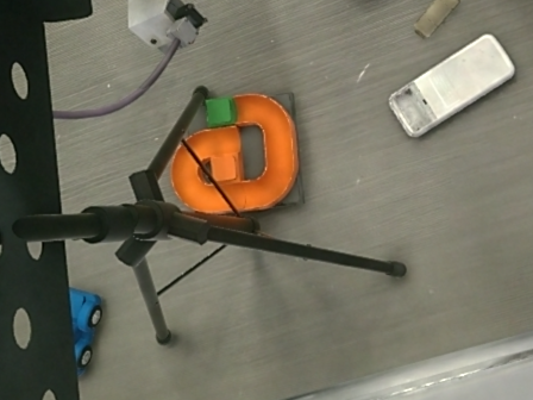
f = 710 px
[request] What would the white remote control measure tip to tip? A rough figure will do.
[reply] 0.14 metres
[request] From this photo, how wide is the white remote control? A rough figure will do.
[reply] 0.05 metres
